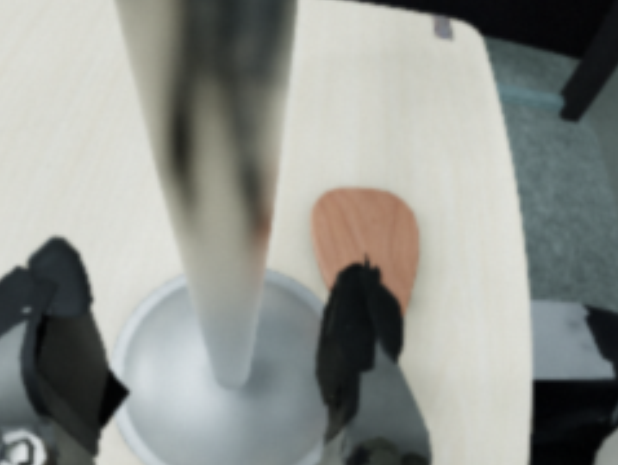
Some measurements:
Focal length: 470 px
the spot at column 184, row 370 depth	0.258 m
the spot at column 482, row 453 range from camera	0.273 m
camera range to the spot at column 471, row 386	0.293 m
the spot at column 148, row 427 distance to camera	0.248 m
